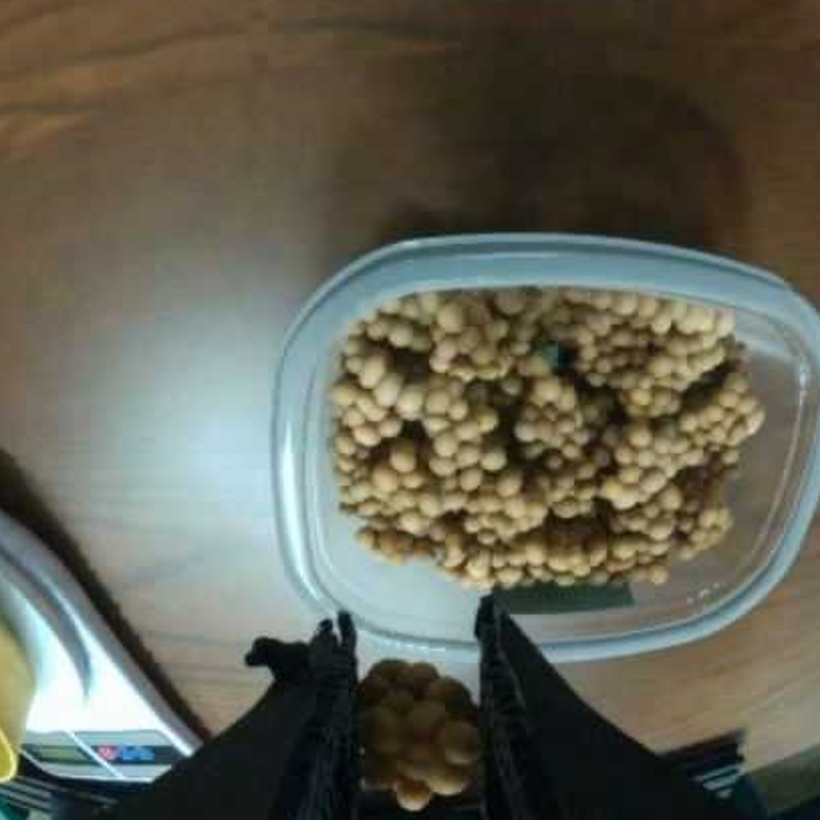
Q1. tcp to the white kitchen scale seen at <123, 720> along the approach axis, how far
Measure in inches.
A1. 4.0

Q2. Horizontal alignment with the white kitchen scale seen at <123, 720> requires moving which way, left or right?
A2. left

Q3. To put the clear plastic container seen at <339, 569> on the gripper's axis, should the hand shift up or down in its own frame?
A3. down

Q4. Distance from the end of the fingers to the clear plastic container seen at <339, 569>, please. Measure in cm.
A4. 7.1

